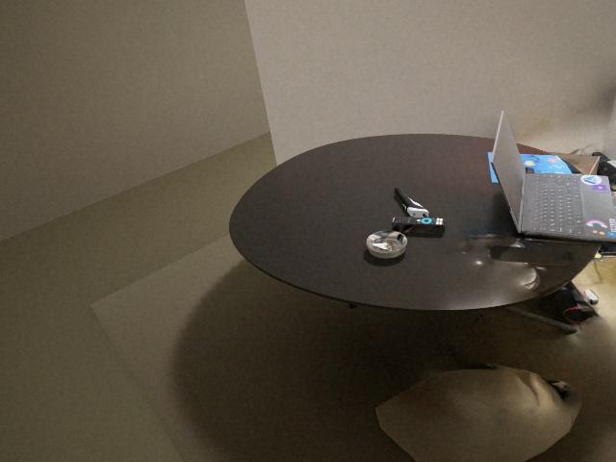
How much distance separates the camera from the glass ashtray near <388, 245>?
I'd say 118.5cm.
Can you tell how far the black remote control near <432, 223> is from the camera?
Its depth is about 120.6cm.
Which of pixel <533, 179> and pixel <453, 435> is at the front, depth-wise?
Pixel <453, 435> is closer to the camera.
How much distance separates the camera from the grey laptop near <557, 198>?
124.0cm or so.
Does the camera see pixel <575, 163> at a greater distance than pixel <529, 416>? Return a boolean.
true
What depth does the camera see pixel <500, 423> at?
Depth: 105.6cm.
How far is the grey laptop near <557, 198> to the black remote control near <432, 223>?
It comes to 35.7cm.
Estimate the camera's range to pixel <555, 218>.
116.9cm or so.
